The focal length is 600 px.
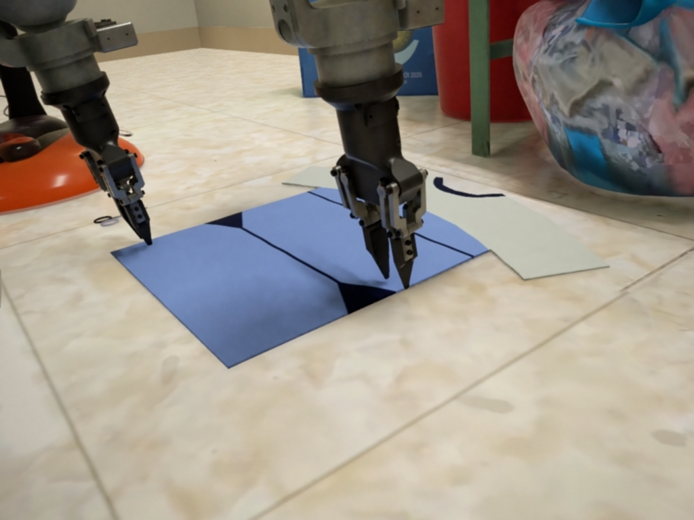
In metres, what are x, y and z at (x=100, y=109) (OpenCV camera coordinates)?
(-0.262, -0.160, 0.634)

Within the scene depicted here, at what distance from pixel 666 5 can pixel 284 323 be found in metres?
0.495

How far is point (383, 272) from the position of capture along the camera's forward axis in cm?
57.8

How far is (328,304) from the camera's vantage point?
1.833 ft

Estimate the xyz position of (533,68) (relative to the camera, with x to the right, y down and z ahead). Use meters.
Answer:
(0.235, -0.242, 0.752)

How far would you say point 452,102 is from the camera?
1.211m

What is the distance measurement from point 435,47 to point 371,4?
85.8 cm

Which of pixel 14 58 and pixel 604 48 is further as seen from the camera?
pixel 604 48

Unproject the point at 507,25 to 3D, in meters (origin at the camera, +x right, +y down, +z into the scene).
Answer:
(0.289, -0.423, 1.075)

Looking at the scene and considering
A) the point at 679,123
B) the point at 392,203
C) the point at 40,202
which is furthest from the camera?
the point at 40,202

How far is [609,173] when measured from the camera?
74.1 cm

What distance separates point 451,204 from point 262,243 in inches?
9.79

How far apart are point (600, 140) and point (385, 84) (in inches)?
14.82

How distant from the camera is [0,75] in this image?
1068 mm

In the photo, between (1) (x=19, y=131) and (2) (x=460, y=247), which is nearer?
(2) (x=460, y=247)

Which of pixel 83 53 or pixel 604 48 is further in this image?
pixel 604 48

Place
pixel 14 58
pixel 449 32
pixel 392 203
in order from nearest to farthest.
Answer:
1. pixel 392 203
2. pixel 14 58
3. pixel 449 32

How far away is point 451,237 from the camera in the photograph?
67.6 centimetres

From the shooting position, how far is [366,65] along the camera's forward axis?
443 millimetres

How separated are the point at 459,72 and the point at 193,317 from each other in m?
0.822

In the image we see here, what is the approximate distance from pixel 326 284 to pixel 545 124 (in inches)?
17.80

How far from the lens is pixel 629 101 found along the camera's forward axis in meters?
0.656

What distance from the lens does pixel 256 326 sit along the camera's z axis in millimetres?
533
